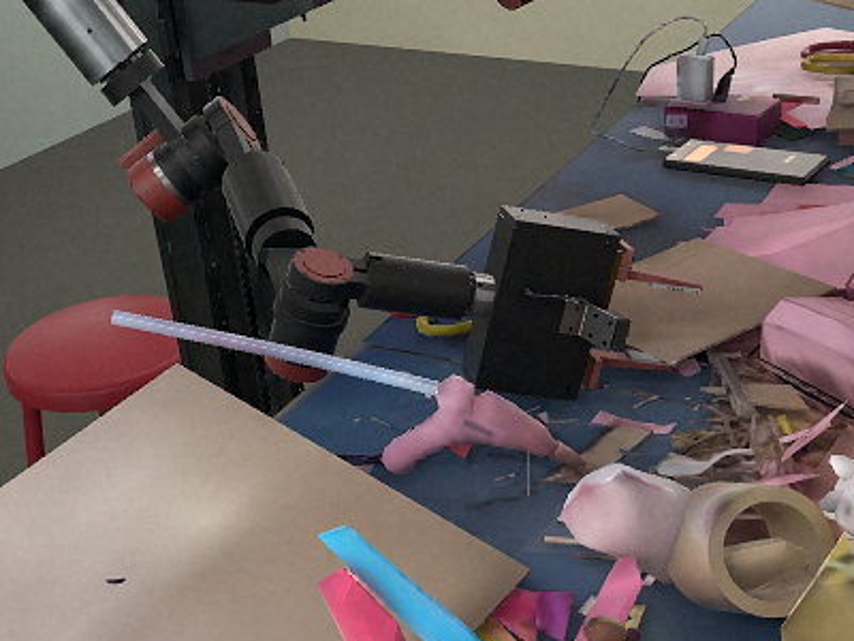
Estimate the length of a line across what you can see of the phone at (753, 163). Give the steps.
Actual size ≈ 16.0 cm
Edges: (671, 153), (819, 171)
Apparent size = √((819 − 671)² + (171 − 153)²) = 149 px
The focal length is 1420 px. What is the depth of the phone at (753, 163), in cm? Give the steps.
Depth = focal length × actual size / apparent size = 1420 × 16.0 / 149 = 152.5 cm
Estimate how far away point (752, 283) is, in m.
1.236
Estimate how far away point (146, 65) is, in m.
1.279
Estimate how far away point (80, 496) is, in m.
0.965
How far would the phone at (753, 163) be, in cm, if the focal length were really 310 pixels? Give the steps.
Depth = focal length × actual size / apparent size = 310 × 16.0 / 149 = 33.3 cm
